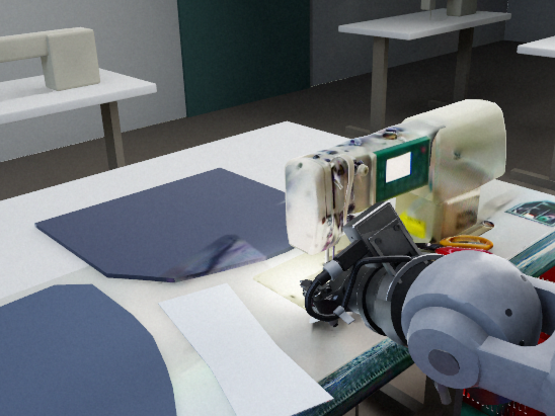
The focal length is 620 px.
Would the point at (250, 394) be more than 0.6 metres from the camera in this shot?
Yes.
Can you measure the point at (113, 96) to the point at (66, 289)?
1.51 metres.
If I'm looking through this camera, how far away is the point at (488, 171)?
1.23 metres.
